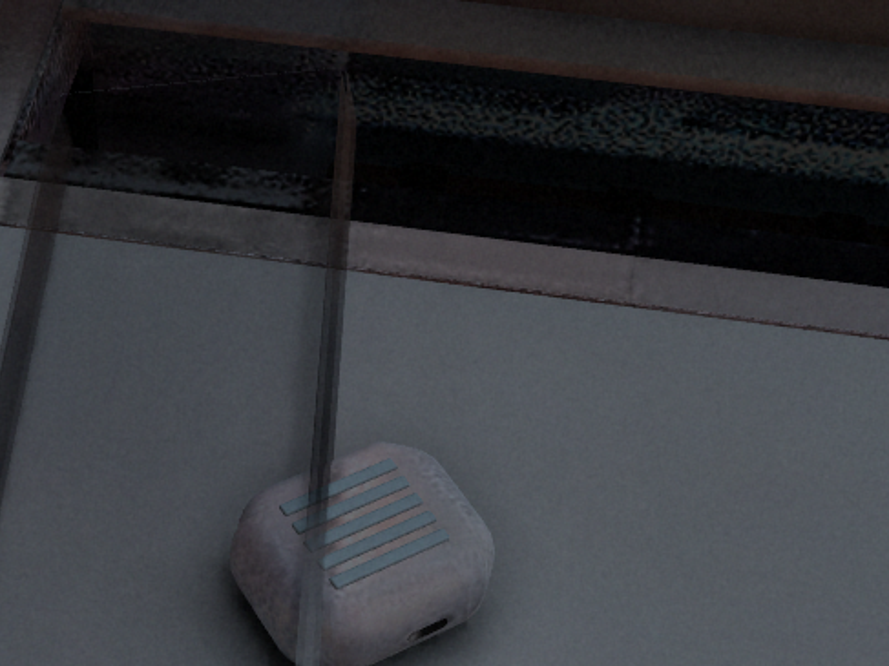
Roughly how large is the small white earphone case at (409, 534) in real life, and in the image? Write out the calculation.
Actual size ≈ 4.1 cm
Edges: (403, 649), (415, 448)
Size in the image = sqrt((415 - 403)^2 + (649 - 448)^2) = 201 px
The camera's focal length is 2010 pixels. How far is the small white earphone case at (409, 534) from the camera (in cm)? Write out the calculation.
Distance from the camera = focal length * actual size / size in the image = 2010 * 4.1 / 201 = 41.0 cm
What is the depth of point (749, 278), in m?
0.467
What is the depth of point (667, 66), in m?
0.510
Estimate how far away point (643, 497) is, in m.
0.428
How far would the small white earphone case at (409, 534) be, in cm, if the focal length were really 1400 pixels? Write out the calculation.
Distance from the camera = focal length * actual size / size in the image = 1400 * 4.1 / 201 = 28.6 cm
